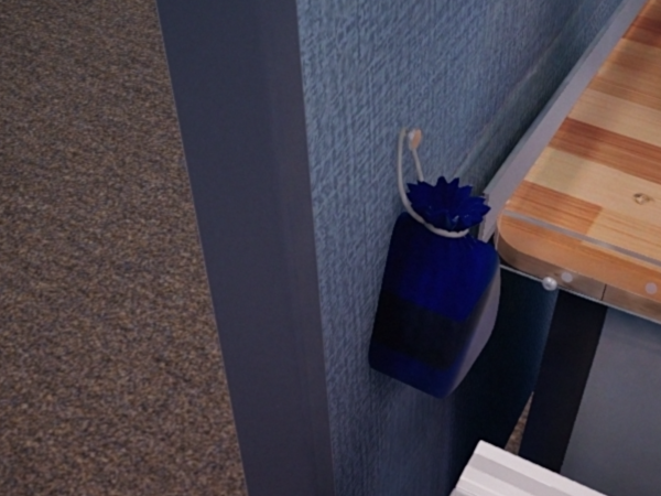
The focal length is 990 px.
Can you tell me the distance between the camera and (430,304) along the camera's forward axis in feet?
1.424

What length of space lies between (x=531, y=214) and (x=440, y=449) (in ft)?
0.739

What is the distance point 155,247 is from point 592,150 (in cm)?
79.0

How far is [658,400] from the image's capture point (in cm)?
48.8

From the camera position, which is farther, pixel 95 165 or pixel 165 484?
pixel 95 165

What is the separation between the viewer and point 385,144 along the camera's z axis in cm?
39.7

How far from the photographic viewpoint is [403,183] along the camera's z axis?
16.91 inches

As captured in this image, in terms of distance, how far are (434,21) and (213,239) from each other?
0.435 ft

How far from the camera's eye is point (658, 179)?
488 mm

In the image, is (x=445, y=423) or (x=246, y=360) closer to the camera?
(x=246, y=360)

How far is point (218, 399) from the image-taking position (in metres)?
1.046

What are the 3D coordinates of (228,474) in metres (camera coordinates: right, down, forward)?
(-0.101, 0.225, 0.979)

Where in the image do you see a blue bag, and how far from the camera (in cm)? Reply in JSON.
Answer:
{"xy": [424, 330], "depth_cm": 43.8}

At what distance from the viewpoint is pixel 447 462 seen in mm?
670

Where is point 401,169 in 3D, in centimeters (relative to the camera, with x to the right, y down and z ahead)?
(3.0, -3.4, 42.2)

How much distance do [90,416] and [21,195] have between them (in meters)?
0.379

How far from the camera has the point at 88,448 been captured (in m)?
1.001

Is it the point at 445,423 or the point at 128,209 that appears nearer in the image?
the point at 445,423
